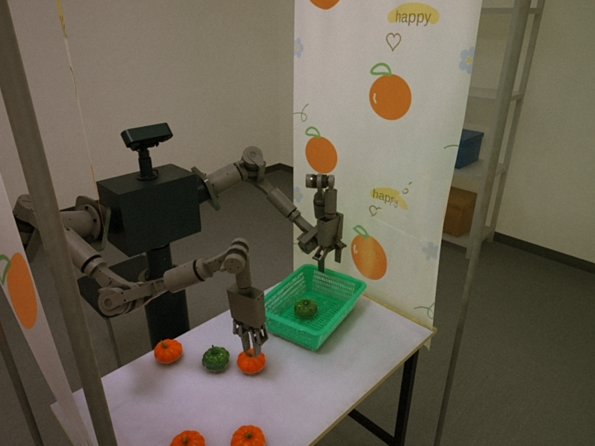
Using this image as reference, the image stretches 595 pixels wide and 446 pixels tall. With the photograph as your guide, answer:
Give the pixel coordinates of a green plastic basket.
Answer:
[308,270]

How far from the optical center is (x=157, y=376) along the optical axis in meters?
1.309

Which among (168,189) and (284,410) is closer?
(284,410)

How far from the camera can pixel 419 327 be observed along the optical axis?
4.989 feet

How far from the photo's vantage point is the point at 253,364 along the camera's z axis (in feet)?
4.254

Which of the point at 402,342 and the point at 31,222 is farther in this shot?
the point at 402,342

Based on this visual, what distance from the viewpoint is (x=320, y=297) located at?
166.6 cm

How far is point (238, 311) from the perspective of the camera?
45.46 inches

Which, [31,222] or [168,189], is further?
[168,189]

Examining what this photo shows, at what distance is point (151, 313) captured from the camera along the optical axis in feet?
5.243

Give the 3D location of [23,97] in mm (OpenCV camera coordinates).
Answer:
(-239, -109, 385)

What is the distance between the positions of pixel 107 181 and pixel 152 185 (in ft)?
0.521

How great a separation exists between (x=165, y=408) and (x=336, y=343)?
55.6 centimetres

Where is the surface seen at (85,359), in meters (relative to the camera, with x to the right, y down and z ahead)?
(-0.244, 0.156, 0.507)

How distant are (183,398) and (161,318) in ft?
1.399

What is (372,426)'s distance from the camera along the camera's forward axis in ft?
5.993

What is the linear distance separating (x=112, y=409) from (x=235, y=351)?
38.1cm

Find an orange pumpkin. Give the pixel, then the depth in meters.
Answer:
(173, 349), 1.347 meters

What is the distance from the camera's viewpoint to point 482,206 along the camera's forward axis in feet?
4.335

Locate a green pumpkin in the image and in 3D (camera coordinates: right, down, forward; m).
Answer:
(216,359), at (-0.239, 0.405, 1.309)
